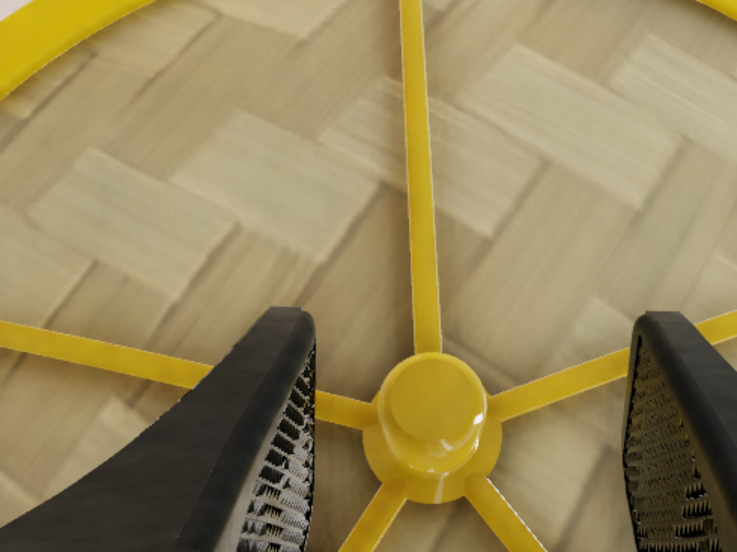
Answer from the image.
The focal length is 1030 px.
[request] How far would my fingertips travel in a straight line to get to pixel (x=42, y=20)? Report lengths in cm.
[reply] 11.0
[request] How far would my fingertips travel in a straight line to get to pixel (x=166, y=125)? Report lengths in cm.
[reply] 7.6
[request] How far would my fingertips travel in a straight line to get to pixel (x=2, y=190)? Report lengths in cm.
[reply] 9.1
